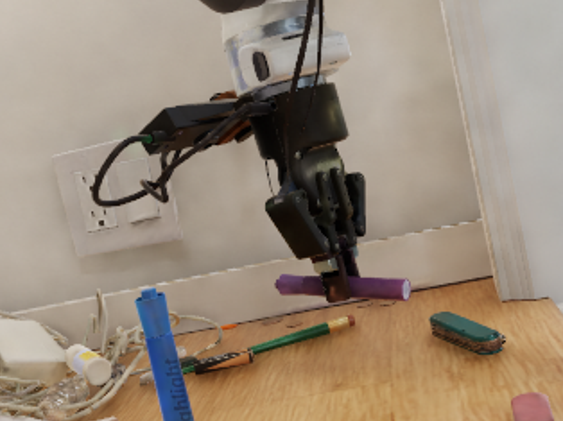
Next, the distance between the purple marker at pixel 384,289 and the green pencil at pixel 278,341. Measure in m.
roughly 0.118 meters
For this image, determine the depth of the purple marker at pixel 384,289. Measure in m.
That's 0.750 meters.
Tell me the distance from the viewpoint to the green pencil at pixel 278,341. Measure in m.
Depth: 0.815 meters.
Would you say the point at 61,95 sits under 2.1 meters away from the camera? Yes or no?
Yes
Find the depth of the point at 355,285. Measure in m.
About 0.763 meters.
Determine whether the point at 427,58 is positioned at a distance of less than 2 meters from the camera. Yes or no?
Yes
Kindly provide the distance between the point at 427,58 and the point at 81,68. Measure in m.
~0.344 meters
